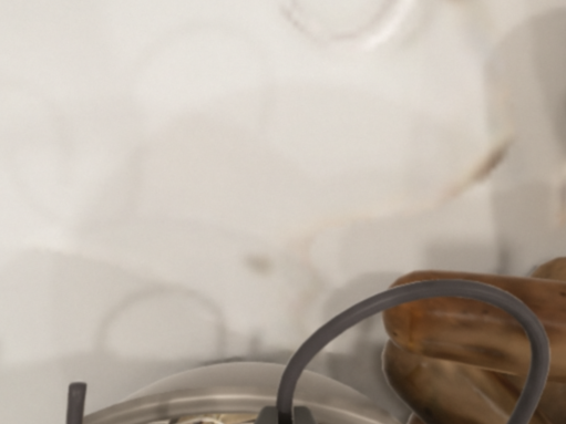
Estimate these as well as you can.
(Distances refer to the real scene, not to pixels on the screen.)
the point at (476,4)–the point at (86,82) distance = 14 centimeters
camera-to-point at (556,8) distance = 17 centimeters
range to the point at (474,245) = 19 centimeters
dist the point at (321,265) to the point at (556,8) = 12 centimeters
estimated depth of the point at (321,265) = 20 centimeters
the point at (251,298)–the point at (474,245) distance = 9 centimeters
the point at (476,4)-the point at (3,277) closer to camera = The point at (476,4)
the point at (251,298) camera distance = 20 centimeters
